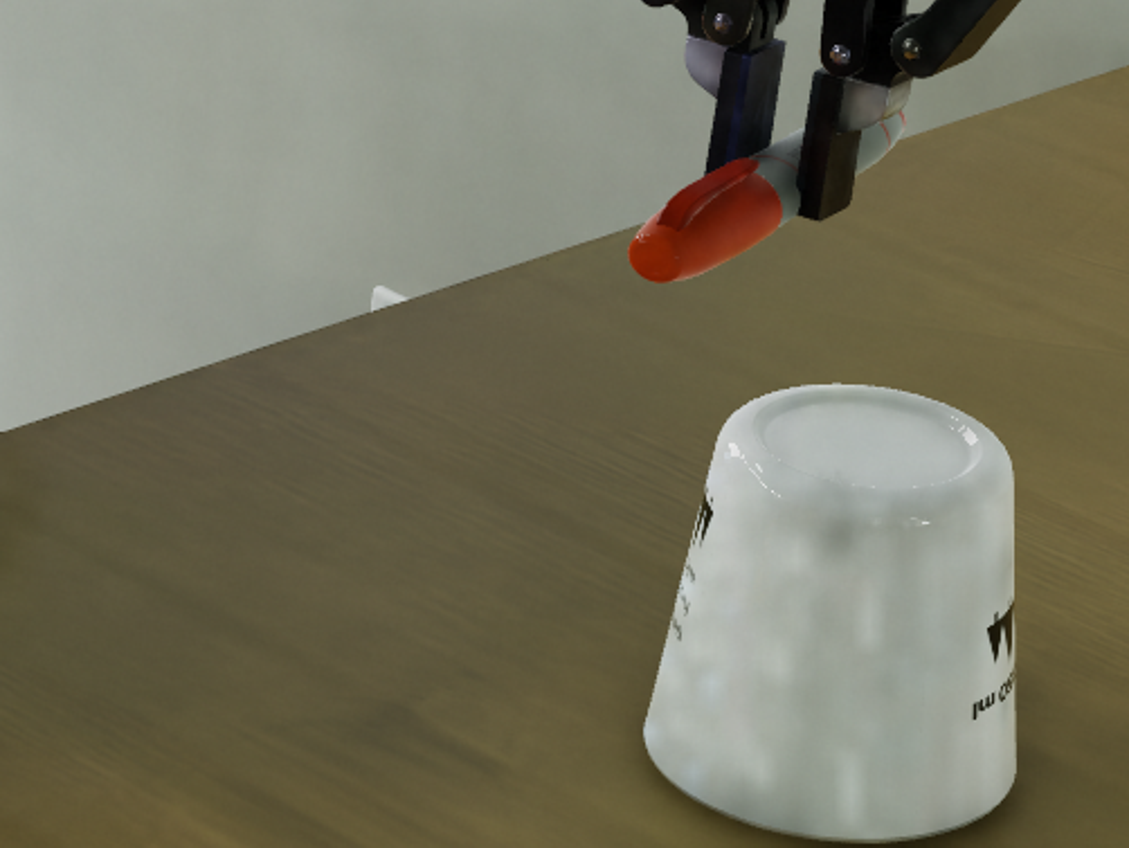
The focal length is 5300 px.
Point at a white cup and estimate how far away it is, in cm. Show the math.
Pixel: (828, 561)
Opposite edges: (829, 384), (829, 841)
Size in the image = 841 − 384 = 457 px
Actual size ≈ 11.8 cm
Depth = focal length × actual size / size in the image = 5300 × 11.8 / 457 = 136.8 cm
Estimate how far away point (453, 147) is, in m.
2.144
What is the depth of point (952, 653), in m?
1.311
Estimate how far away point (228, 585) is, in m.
1.410
